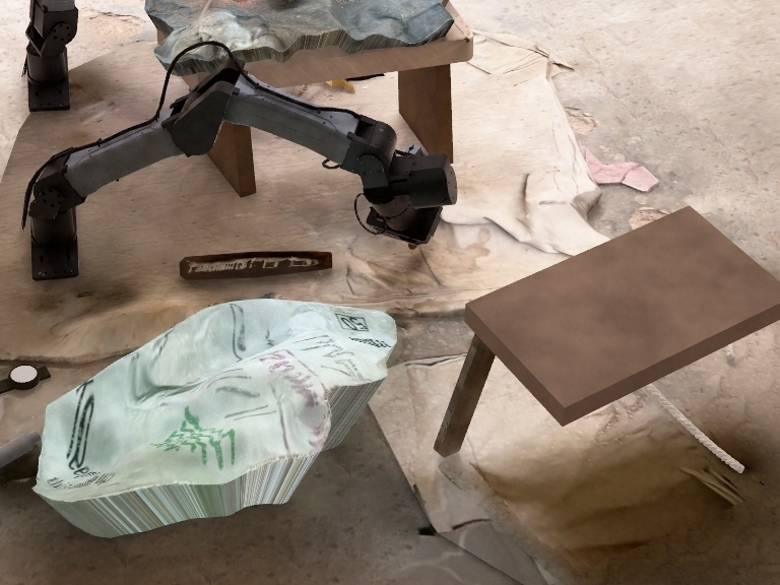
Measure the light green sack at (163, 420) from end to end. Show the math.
Physical size ≈ 44.8 cm
Endpoints: (42, 444), (383, 379)
Size in the image = √((383 − 42)² + (444 − 379)²) = 347 px
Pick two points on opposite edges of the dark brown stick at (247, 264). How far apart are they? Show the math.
Physical size ≈ 22.7 cm
Endpoints: (180, 269), (332, 259)
Size in the image = √((332 − 180)² + (269 − 259)²) = 152 px
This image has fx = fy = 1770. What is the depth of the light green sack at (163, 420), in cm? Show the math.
Depth = focal length × physical size / size in the image = 1770 × 44.8 / 347 = 228.5 cm
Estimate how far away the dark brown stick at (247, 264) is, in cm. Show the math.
Depth = focal length × physical size / size in the image = 1770 × 22.7 / 152 = 264.3 cm
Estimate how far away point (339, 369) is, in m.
2.280
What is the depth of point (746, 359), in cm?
253.9
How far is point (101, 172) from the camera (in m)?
2.591
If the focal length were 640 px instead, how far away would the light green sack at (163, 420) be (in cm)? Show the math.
Depth = focal length × physical size / size in the image = 640 × 44.8 / 347 = 82.6 cm
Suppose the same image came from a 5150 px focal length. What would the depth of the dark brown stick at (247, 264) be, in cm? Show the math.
Depth = focal length × physical size / size in the image = 5150 × 22.7 / 152 = 769.1 cm
